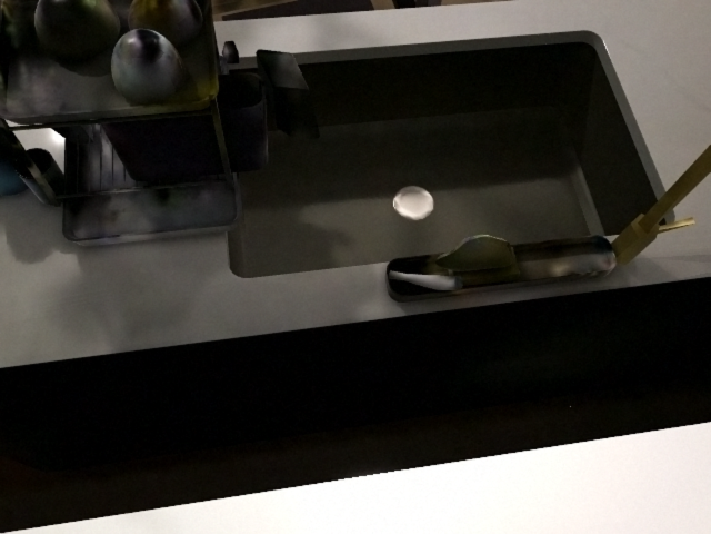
Which lies at a shorter distance from the camera: the white utensil seen at [429, 282] or point [243, 36]?

the white utensil seen at [429, 282]

What's the distance to point [184, 270] from the camera position?

102 centimeters

Find the distance between point [402, 461] and the camera.

180 centimeters

i need the depth for point [156, 309]

99 centimeters

What depth would a depth sensor at the camera report for point [600, 198]?

136 centimeters

